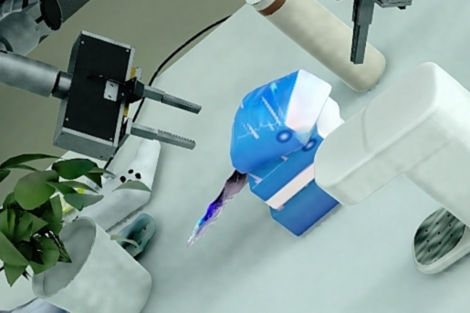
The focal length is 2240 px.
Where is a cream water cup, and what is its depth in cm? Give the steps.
Position in the image: (293, 19)
Edge pixels: (313, 57), (342, 21)
Size in pixels = √((342 − 313)² + (57 − 21)²) = 46 px
Real size ≈ 6.3 cm
Depth = focal length × real size ÷ size in pixels = 2240 × 6.3 ÷ 46 = 306.8 cm
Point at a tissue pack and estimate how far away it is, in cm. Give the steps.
Position in the image: (272, 135)
Edge pixels: (231, 139), (328, 95)
Size in pixels = √((328 − 231)² + (139 − 95)²) = 107 px
Real size ≈ 14.1 cm
Depth = focal length × real size ÷ size in pixels = 2240 × 14.1 ÷ 107 = 295.2 cm
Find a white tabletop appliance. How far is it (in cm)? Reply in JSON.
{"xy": [411, 139], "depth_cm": 259.7}
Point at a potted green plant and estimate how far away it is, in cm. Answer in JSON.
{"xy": [73, 270], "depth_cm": 319.6}
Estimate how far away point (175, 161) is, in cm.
339.7
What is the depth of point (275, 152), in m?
2.939
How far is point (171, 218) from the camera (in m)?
3.308
